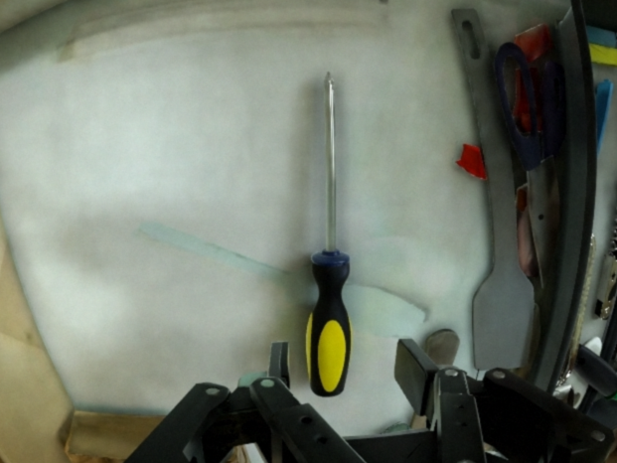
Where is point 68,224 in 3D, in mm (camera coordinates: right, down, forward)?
(-158, -7, 194)

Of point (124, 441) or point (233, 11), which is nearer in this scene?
point (233, 11)

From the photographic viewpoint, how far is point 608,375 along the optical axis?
9.26 inches

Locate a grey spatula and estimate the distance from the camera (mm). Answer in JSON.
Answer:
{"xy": [506, 350], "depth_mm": 236}

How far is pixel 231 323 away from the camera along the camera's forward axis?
22.1cm

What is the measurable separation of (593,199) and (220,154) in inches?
8.87

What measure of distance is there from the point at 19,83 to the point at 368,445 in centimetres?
27.6

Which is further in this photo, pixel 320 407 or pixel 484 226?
pixel 320 407

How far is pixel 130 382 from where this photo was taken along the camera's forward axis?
23.0cm

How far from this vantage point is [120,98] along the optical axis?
0.178m

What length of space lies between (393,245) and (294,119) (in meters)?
0.097

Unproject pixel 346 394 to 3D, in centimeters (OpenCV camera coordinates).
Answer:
(3.0, 12.3, 24.4)

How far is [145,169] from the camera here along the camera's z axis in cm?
19.0

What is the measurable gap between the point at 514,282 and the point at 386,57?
6.78 inches

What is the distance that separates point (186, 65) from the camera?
0.579ft

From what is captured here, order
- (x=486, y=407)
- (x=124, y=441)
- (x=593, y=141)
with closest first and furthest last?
(x=486, y=407), (x=593, y=141), (x=124, y=441)

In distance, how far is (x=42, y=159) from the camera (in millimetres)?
181

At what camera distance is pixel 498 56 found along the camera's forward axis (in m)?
0.172
